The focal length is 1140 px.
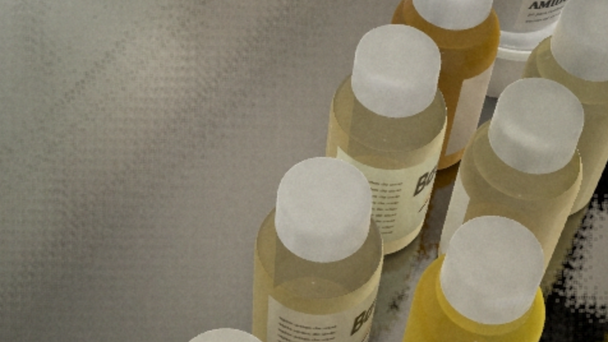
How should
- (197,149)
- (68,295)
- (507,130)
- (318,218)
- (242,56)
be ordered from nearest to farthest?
(318,218), (507,130), (68,295), (197,149), (242,56)

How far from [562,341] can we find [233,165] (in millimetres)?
150

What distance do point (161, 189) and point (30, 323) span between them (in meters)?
0.075

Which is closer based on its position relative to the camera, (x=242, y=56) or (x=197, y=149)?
(x=197, y=149)

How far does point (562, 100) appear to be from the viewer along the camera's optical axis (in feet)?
1.223

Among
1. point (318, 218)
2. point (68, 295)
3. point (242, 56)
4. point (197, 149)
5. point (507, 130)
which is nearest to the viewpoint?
point (318, 218)

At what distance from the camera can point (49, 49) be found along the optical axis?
50.5 cm

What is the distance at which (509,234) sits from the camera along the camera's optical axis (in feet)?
1.117

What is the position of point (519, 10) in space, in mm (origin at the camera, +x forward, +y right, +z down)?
(455, 87, -65)

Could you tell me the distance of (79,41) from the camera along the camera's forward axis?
0.508 metres

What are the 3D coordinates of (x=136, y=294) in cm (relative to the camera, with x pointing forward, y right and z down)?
(43.5, -6.3, 4.7)

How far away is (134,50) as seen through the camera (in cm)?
50.7

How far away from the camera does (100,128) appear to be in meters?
0.480

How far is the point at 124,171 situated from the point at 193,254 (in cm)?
4.9

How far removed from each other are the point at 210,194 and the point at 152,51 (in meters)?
0.082

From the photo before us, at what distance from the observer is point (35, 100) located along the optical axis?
0.488 metres

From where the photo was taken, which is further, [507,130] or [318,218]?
[507,130]

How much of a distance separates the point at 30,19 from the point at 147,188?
0.108 meters

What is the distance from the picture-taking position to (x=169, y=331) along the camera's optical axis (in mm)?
427

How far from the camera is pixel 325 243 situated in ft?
1.125

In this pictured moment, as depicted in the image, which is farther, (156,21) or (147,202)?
(156,21)

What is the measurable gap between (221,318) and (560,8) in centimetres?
18.5

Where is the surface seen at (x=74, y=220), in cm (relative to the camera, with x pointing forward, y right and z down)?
(45.3, -9.0, 1.9)
